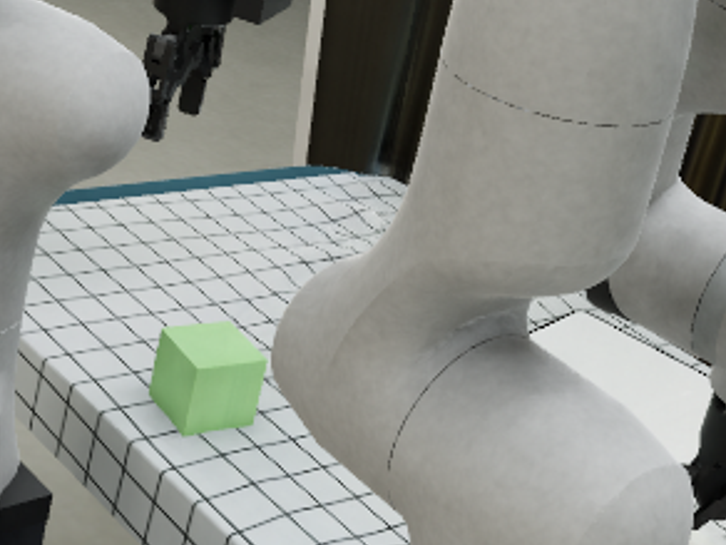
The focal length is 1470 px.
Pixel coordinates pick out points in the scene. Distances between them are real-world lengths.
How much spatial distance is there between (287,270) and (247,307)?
10.6cm

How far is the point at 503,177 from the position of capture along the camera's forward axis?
2.070 feet

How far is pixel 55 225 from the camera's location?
5.421 ft

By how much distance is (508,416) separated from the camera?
2.241 feet

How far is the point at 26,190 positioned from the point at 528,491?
1.646ft

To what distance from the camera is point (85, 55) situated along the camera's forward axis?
38.91 inches

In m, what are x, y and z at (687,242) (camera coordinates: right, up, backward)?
(0.212, 0.019, -0.948)

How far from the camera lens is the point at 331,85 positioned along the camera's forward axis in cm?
229.5

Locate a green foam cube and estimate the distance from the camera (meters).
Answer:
(207,384), 1.318 meters

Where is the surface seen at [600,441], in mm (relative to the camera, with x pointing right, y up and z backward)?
(108, -77, -668)

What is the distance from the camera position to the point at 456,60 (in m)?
0.64

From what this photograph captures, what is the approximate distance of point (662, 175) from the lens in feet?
3.11

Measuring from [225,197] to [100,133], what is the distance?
82.6cm

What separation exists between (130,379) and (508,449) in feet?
2.55

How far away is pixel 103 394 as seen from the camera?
53.83 inches
